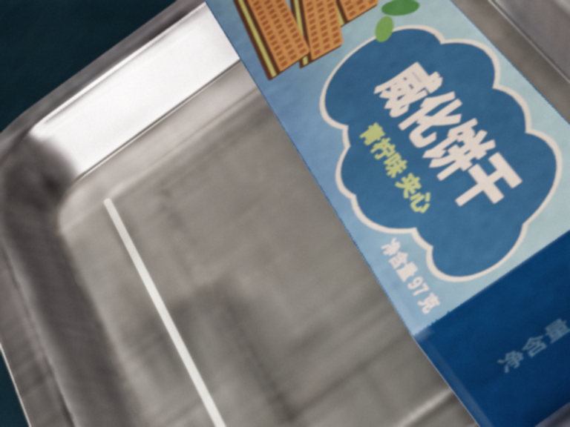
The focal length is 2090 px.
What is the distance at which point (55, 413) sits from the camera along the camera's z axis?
53.7cm

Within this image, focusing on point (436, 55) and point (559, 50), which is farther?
point (559, 50)

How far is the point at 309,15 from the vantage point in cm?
54.9

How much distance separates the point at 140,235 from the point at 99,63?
2.77 inches

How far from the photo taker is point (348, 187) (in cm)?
48.9

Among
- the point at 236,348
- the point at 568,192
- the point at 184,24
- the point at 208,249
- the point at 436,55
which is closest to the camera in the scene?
the point at 568,192

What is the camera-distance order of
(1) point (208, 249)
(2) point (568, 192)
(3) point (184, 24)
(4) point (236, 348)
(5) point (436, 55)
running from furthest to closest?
1. (3) point (184, 24)
2. (1) point (208, 249)
3. (4) point (236, 348)
4. (5) point (436, 55)
5. (2) point (568, 192)

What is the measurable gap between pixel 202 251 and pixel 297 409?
0.08 metres

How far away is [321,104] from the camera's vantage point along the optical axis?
51.8 centimetres

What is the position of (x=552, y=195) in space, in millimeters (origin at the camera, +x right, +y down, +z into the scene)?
(57, -4, 449)

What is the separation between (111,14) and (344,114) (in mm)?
217

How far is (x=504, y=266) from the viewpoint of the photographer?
442mm

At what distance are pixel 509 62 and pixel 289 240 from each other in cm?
10.2

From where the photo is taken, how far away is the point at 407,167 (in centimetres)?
48.2

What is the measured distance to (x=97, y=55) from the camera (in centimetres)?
69.5

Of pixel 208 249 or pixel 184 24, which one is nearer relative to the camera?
pixel 208 249

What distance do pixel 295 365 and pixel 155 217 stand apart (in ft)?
0.31

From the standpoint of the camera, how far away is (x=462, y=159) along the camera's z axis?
0.47m

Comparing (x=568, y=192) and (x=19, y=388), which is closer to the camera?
(x=568, y=192)

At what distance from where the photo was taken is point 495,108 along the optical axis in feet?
1.57

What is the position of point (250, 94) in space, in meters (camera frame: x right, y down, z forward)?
(-0.010, -0.036, 0.625)

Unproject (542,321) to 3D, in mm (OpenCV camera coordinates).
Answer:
(55, 23, 449)
